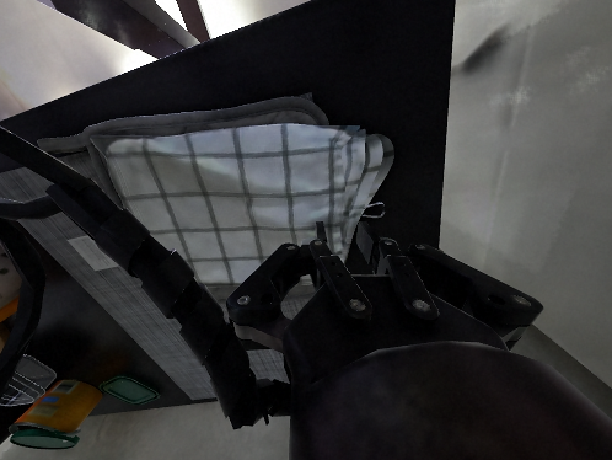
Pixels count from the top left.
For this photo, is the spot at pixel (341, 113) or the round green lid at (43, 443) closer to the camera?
the spot at pixel (341, 113)

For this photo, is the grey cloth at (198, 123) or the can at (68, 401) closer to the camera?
the grey cloth

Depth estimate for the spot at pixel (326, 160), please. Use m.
about 0.153 meters

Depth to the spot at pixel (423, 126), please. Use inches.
about 6.2 inches

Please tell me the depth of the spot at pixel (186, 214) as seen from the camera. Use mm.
about 173 millimeters

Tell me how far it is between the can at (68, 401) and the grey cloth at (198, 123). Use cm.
about 53.1 centimeters

